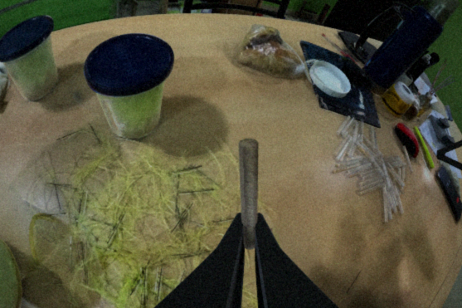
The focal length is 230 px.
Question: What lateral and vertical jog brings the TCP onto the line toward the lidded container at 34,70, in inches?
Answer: left: 12.2 inches, then up: 3.7 inches

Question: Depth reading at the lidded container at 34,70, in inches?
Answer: about 7.6 inches

